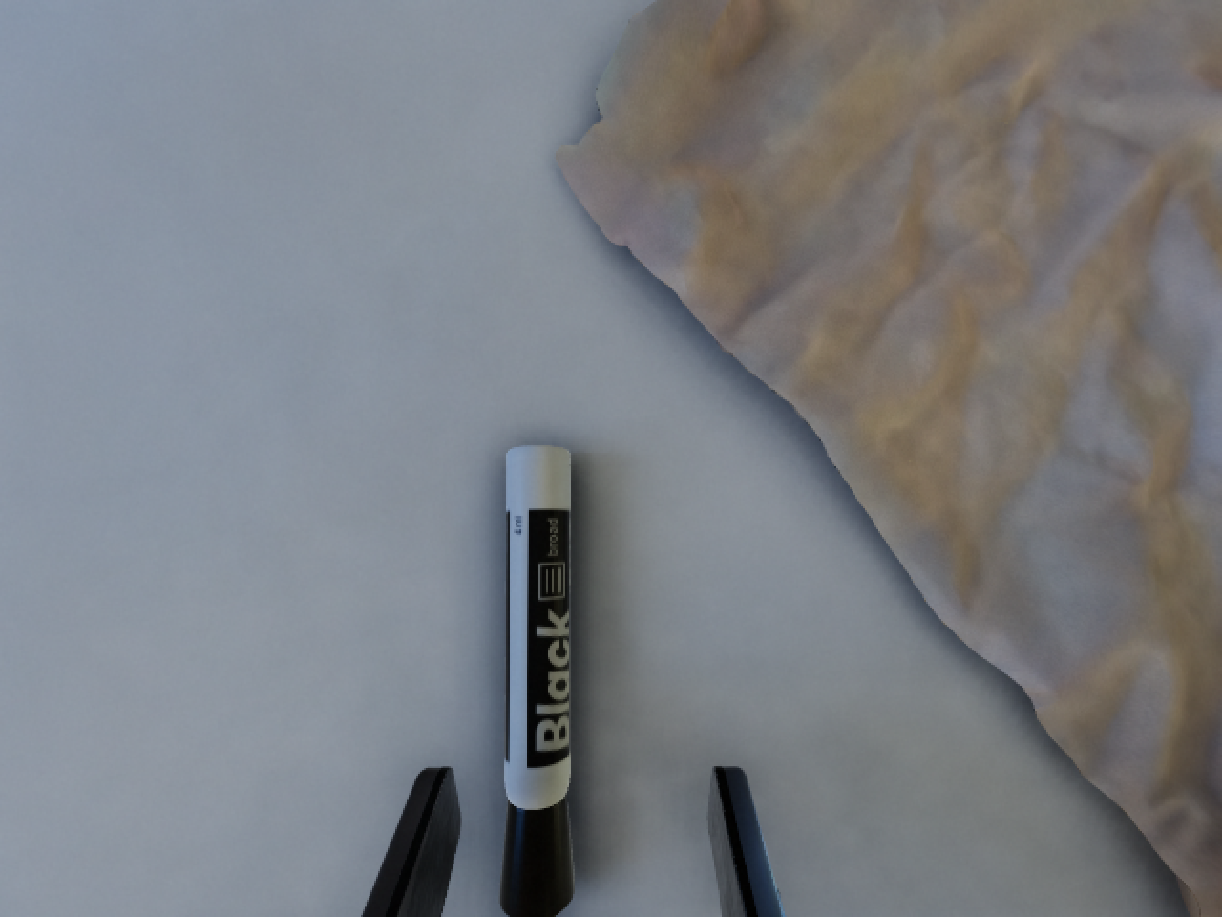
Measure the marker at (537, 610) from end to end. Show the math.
Actual span ≈ 9.1 cm
Edges: (537, 445), (537, 809)
Span in the image = 809 - 445 = 364 px
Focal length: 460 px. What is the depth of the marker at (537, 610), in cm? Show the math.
Depth = focal length × actual span / span in the image = 460 × 9.1 / 364 = 11.5 cm
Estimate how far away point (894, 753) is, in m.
0.135
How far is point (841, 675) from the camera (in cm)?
13.8
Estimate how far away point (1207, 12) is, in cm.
16.0
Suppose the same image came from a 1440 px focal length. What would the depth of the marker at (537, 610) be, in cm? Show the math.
Depth = focal length × actual span / span in the image = 1440 × 9.1 / 364 = 36.0 cm
